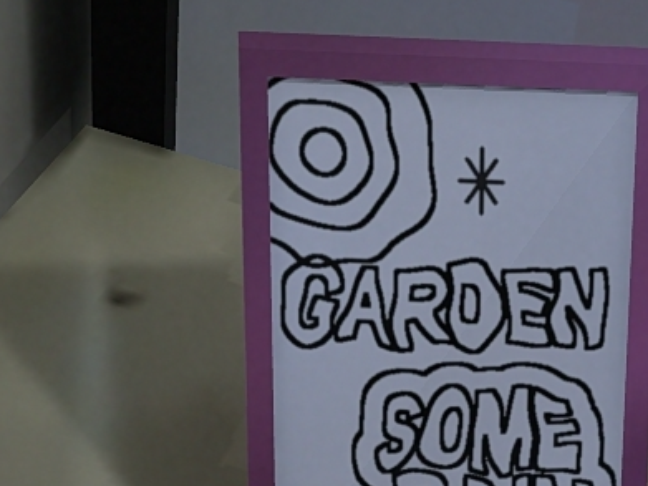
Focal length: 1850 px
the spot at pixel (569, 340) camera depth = 60 centimeters
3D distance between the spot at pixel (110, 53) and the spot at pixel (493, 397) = 28 centimeters
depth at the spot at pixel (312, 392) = 60 centimeters
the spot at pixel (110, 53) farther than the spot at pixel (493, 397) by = 19 centimeters
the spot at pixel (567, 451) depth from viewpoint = 61 centimeters
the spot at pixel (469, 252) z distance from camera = 59 centimeters
